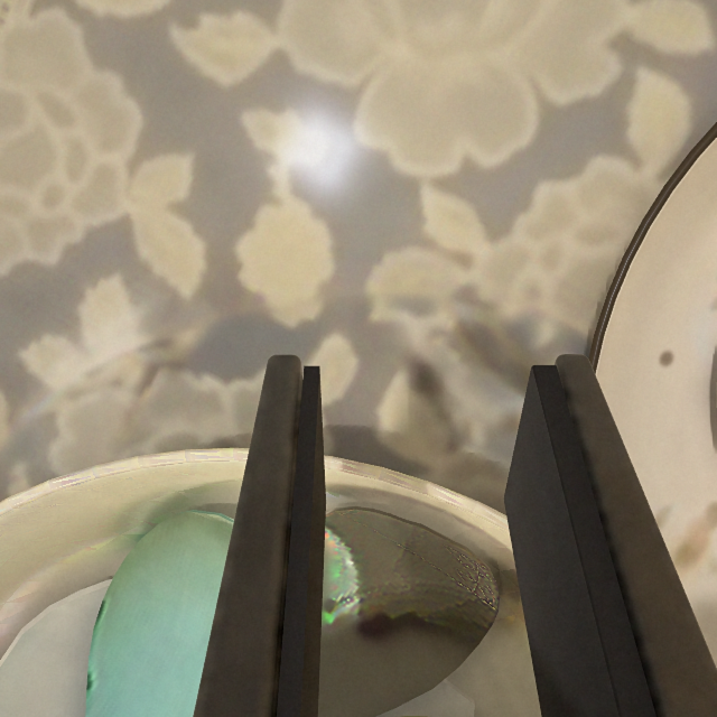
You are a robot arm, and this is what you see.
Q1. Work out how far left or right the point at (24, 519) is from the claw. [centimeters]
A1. 8.4 centimeters to the left

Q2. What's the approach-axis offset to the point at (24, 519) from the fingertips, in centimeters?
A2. approx. 3.1 centimeters

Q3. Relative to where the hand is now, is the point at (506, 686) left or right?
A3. right

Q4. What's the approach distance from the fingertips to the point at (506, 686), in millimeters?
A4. approx. 28 millimeters

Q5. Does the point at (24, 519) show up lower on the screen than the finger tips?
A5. yes

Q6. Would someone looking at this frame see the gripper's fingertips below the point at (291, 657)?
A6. no

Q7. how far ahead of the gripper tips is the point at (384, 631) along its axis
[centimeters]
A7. approx. 3.5 centimeters

